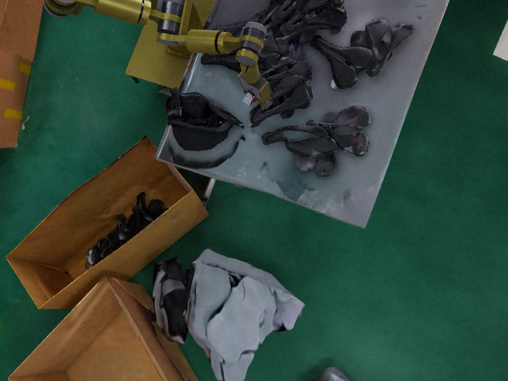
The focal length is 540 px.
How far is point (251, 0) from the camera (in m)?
2.11
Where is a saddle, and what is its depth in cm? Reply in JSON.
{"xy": [303, 90], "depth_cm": 193.6}
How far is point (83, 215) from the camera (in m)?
2.65
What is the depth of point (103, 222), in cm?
285.6
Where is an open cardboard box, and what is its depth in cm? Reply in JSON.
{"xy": [77, 218], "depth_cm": 263.1}
